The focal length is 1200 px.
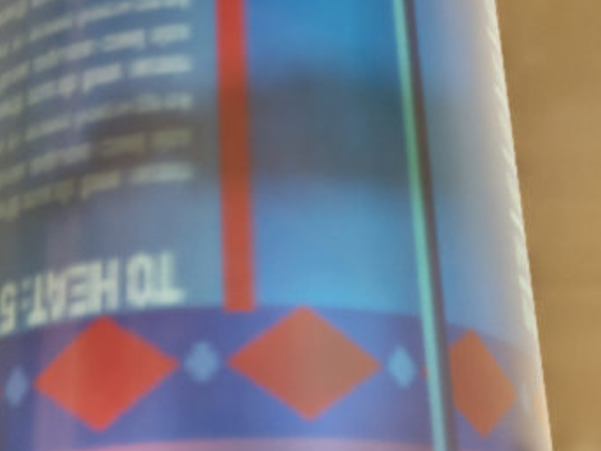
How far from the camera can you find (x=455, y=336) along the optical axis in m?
0.118

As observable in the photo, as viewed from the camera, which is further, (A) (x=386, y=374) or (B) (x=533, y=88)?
(B) (x=533, y=88)

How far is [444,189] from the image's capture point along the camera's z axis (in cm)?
12.5

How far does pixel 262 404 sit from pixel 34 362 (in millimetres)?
23

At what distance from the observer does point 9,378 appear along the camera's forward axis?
11.4 centimetres

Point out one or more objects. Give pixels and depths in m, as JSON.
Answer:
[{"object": "cylindrical can", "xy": [269, 371], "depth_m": 0.108}]

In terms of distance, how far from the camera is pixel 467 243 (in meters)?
0.124

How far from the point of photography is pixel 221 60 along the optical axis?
0.121m

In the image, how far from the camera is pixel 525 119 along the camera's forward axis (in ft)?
0.672

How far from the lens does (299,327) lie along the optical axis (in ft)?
0.362

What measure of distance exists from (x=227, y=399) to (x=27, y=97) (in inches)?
1.62

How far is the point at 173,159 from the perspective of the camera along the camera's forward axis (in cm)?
11.7

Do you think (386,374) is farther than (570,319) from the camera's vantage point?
No

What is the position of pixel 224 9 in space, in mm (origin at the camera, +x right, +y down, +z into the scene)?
(-8, -22, 124)

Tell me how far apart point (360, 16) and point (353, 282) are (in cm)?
3.0

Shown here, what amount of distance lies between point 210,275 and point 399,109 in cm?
2.8

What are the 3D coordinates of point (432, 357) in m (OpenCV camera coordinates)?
(0.013, 0.013, 0.115)

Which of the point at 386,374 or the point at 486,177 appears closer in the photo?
the point at 386,374
